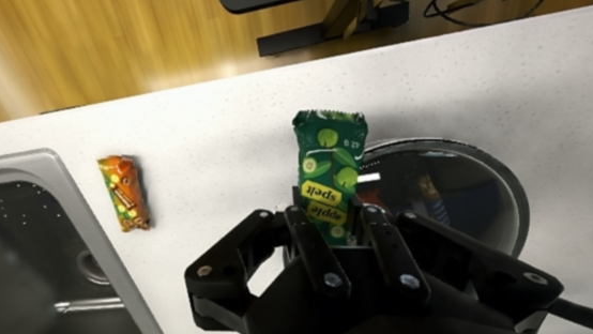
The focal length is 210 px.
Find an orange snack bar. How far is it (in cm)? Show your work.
Position in the image: (127, 184)
Edges: (112, 155), (139, 229)
Size in the image = √((139 − 112)² + (229 − 155)²) = 79 px
Actual size ≈ 11.4 cm
Depth = focal length × actual size / size in the image = 210 × 11.4 / 79 = 30.3 cm
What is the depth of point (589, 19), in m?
0.211
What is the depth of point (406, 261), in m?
0.077
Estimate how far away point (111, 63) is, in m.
1.021
